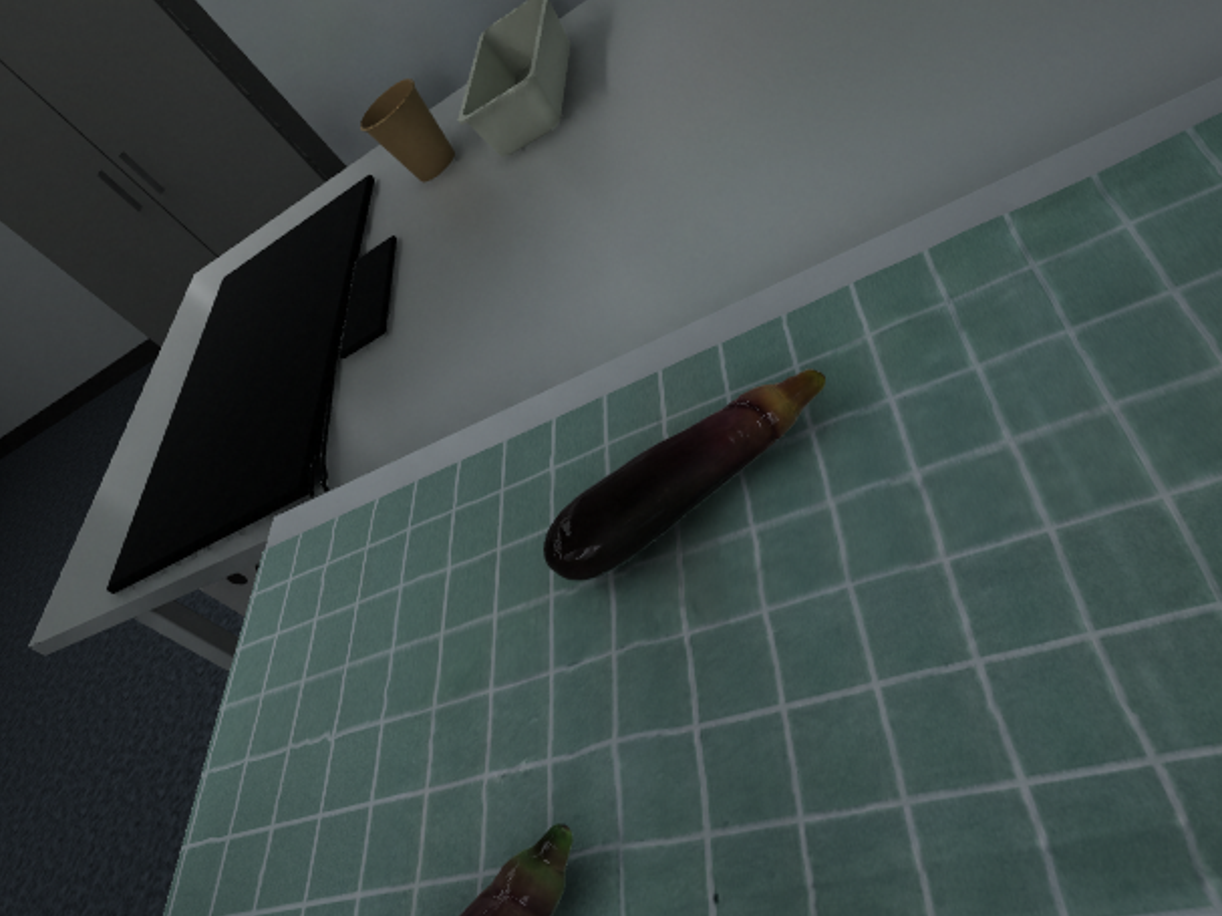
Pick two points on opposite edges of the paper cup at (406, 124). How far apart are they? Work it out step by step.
Actual size ~ 11.3 cm
Endpoints: (378, 96), (448, 167)
Size in the image = sqrt((448 - 378)**2 + (167 - 96)**2) = 100 px
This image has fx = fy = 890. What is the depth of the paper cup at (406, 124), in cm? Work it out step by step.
Depth = focal length * actual size / size in the image = 890 * 11.3 / 100 = 100.6 cm
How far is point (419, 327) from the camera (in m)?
0.838
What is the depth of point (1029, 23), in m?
0.569
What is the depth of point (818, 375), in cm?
43.6
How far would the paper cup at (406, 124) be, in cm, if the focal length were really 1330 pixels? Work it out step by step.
Depth = focal length * actual size / size in the image = 1330 * 11.3 / 100 = 150.3 cm
